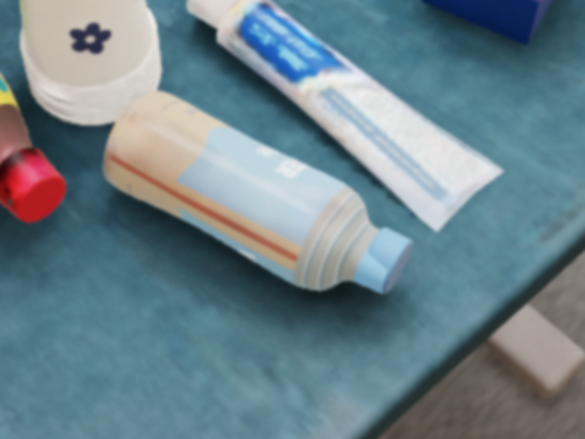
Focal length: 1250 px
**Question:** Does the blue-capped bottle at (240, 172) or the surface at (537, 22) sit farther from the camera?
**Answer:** Of the blue-capped bottle at (240, 172) and the surface at (537, 22), the more distant from the viewpoint is the surface at (537, 22).

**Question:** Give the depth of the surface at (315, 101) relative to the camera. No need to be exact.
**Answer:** In camera coordinates, the surface at (315, 101) has a depth of 69 cm.

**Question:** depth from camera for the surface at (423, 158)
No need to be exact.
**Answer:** From where the picture was taken, the surface at (423, 158) is about 68 cm away.

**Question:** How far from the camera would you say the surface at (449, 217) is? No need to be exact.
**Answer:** The surface at (449, 217) appears at a camera distance of 67 cm.

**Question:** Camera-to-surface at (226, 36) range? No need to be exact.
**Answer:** From the lens, the surface at (226, 36) is about 71 cm away.

